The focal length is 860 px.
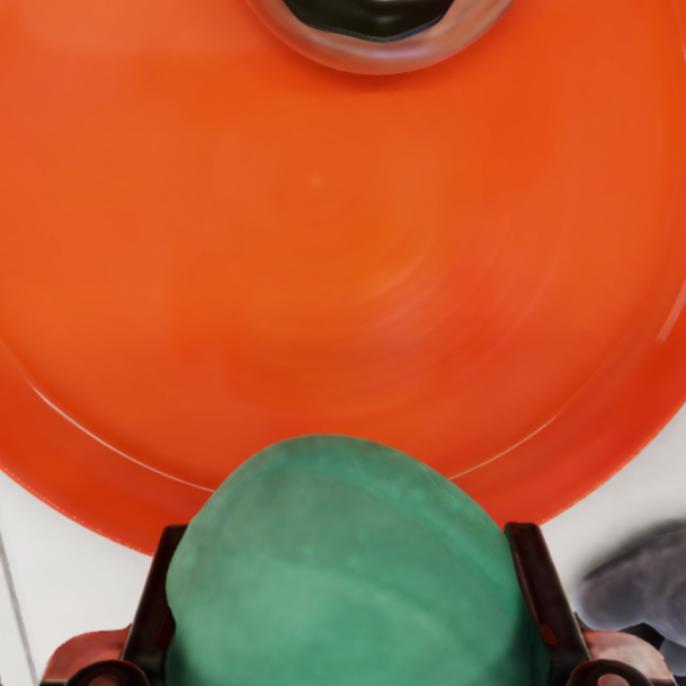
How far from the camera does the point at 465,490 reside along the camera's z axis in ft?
0.684

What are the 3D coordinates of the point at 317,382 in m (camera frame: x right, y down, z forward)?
(-0.006, 0.009, 0.201)

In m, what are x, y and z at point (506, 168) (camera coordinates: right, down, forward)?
(0.035, -0.037, 0.184)

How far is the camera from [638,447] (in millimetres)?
189

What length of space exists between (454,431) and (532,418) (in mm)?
19

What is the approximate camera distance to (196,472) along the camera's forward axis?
20.9 centimetres

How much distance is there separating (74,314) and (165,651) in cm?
9.1

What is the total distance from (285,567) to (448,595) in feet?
0.082

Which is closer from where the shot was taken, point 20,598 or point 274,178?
point 274,178

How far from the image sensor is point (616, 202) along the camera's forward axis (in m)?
0.188

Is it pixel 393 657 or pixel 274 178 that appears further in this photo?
pixel 274 178

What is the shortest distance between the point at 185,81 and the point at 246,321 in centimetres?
5.3

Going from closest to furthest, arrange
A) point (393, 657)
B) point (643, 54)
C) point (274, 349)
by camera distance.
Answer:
point (393, 657), point (643, 54), point (274, 349)

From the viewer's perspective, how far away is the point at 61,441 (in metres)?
0.200

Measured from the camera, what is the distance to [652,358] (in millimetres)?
194

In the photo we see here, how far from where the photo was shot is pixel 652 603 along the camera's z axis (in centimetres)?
20.6

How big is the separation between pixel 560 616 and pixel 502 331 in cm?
7.9

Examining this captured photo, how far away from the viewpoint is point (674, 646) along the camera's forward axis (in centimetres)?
22.2

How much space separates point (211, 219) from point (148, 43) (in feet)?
0.123

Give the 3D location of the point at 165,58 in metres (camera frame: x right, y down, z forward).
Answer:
(-0.036, -0.058, 0.174)

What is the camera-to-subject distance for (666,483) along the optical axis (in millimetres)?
216

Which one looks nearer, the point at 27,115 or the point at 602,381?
the point at 27,115

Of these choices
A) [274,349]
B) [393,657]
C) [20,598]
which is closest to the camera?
[393,657]
